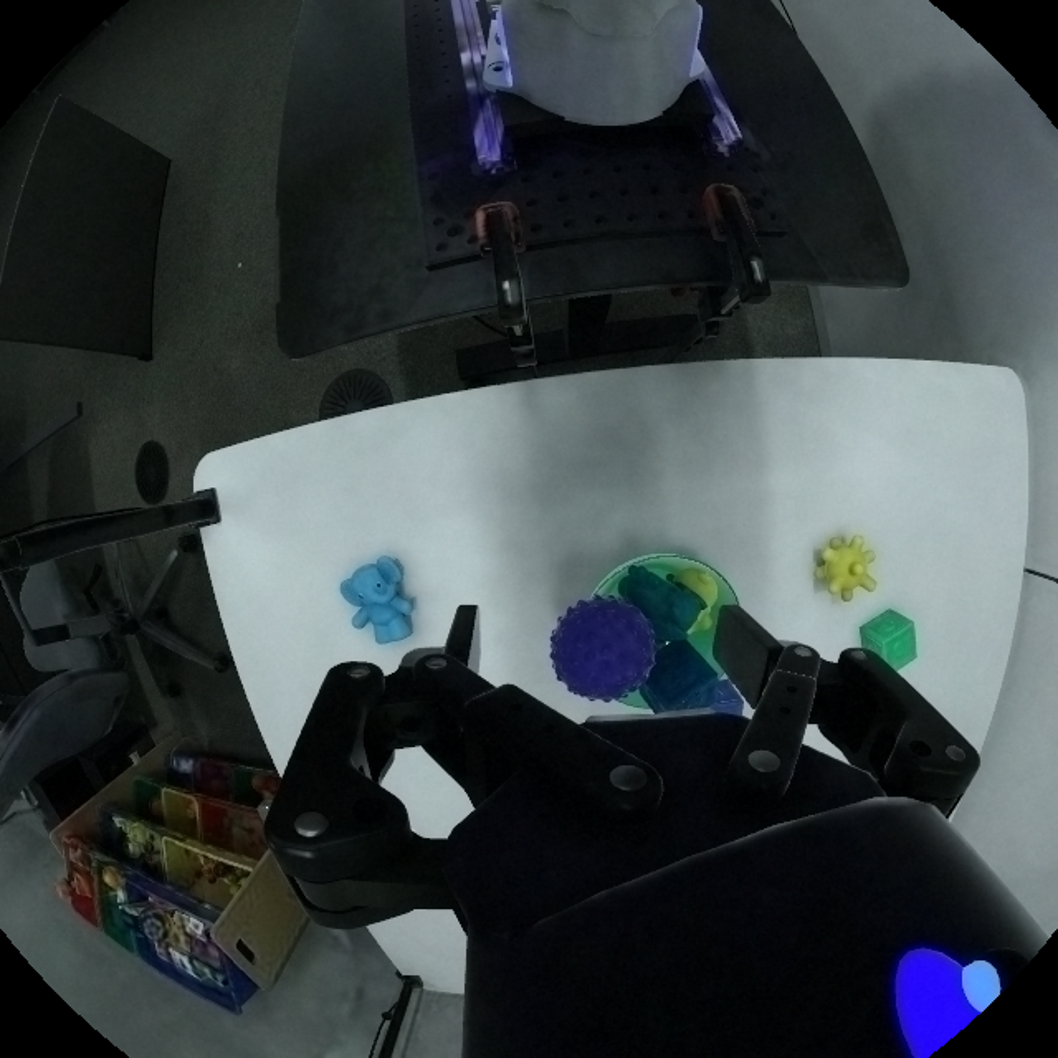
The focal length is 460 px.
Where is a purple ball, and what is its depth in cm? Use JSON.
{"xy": [615, 652], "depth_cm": 30.8}
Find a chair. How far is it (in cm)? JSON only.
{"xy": [61, 701], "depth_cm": 67.5}
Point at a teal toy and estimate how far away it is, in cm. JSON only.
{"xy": [676, 602], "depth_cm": 34.9}
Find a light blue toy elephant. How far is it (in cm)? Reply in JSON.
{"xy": [389, 625], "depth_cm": 46.6}
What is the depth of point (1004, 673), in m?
0.44
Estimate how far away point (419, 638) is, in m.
0.49
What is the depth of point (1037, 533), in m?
0.38
